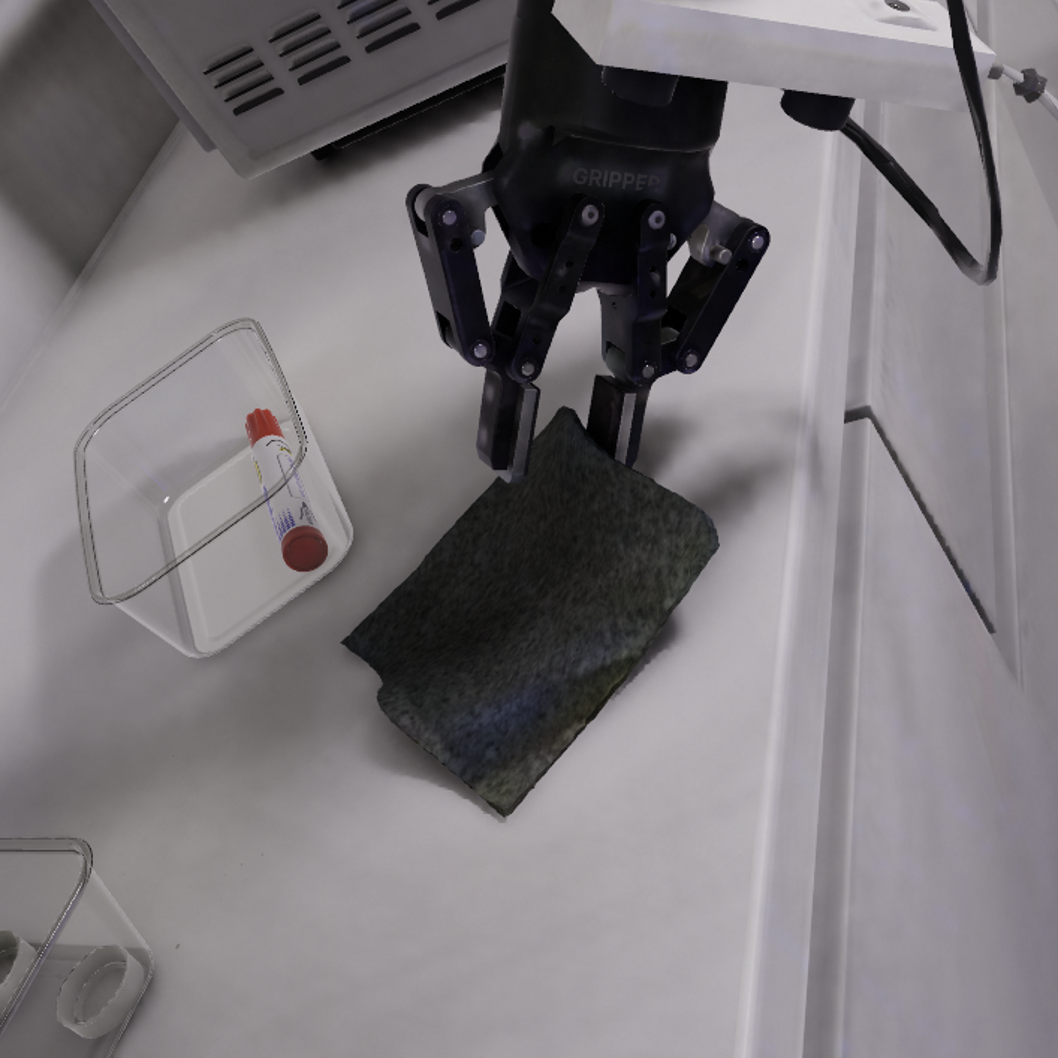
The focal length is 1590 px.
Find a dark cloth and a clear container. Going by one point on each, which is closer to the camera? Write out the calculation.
Dark cloth: pixel (582, 593), depth ~ 55.6 cm
Clear container: pixel (174, 488), depth ~ 80.3 cm
Depths: 55.6 < 80.3
Closer: dark cloth
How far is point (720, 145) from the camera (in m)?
0.775
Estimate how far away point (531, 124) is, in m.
0.518
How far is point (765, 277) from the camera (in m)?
0.671
